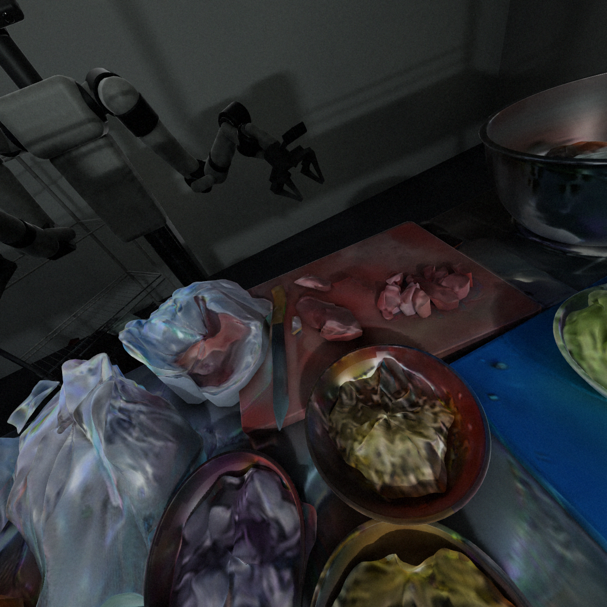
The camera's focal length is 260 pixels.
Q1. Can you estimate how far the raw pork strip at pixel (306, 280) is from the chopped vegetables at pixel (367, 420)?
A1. approx 29.8 centimeters

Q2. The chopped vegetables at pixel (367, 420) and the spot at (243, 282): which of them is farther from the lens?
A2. The spot at (243, 282).

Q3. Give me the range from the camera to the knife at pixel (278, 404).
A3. 36.7 centimeters.

